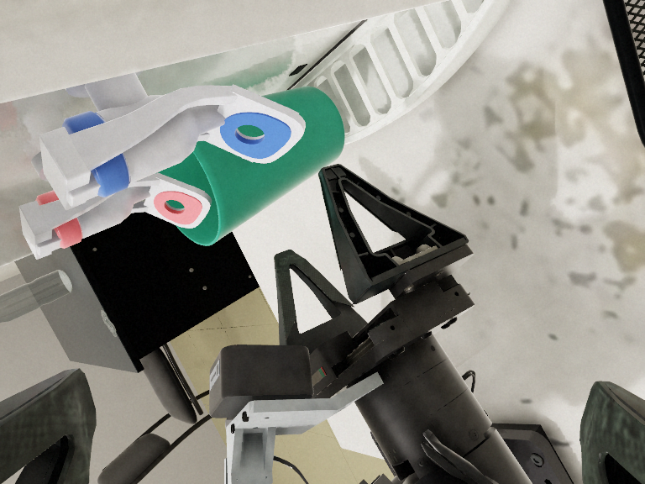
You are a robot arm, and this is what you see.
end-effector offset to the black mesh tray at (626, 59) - right: 113mm; up: 46mm; forward: 143mm
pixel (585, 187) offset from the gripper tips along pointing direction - 185mm
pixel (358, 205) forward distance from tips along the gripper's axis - 302mm
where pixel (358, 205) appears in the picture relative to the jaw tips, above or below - above
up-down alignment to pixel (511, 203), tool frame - down: 44mm
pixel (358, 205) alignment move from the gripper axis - right: 15mm; down: 84mm
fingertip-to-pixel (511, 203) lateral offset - right: 104mm
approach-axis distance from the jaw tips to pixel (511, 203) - 213mm
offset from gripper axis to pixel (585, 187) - right: 131mm; down: 23mm
